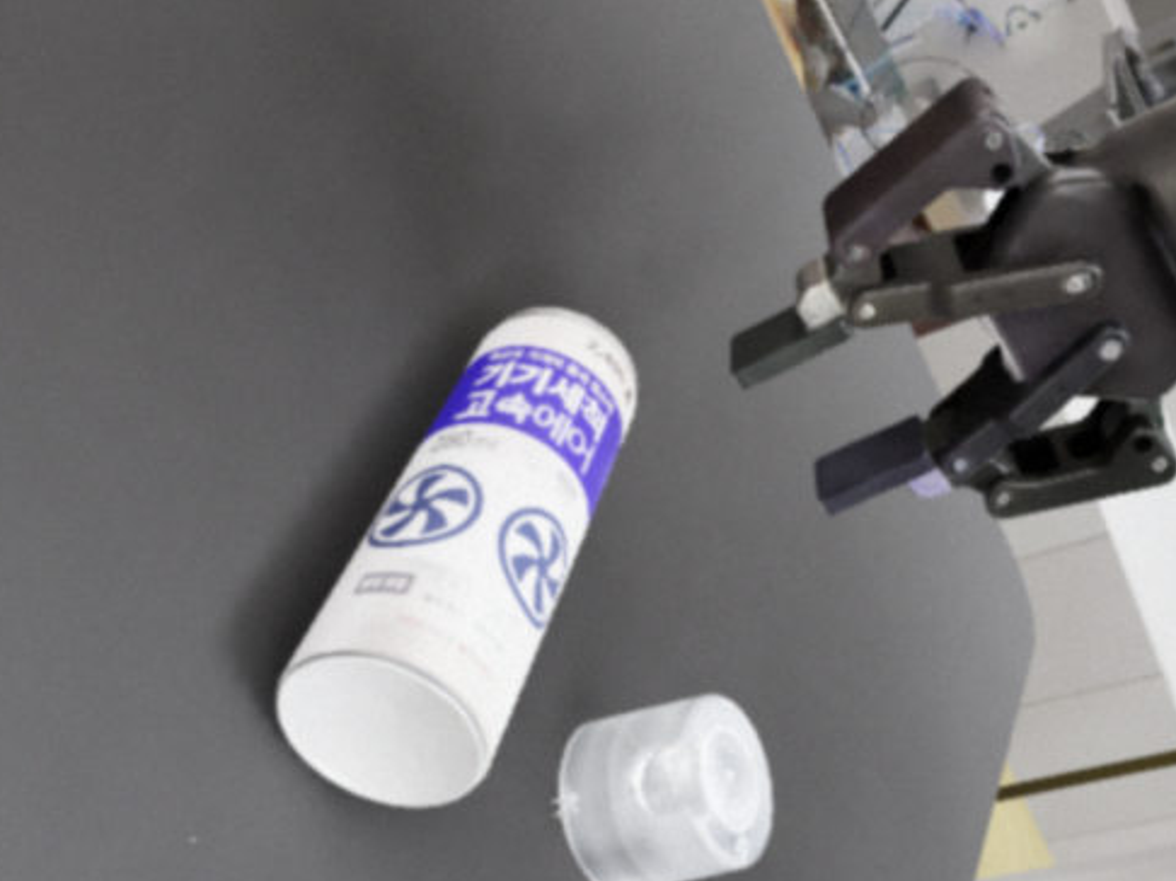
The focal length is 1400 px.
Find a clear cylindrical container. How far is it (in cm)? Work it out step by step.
Position in the image: (642, 763)
Opposite edges: (563, 818), (768, 771)
Size in pixels = √((768 − 563)² + (818 − 771)²) = 210 px
Real size ≈ 7.5 cm
Distance from the camera = focal length × real size ÷ size in pixels = 1400 × 7.5 ÷ 210 = 50.0 cm
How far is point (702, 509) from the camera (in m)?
0.63
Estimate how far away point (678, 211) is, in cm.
71.6
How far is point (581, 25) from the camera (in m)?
0.69
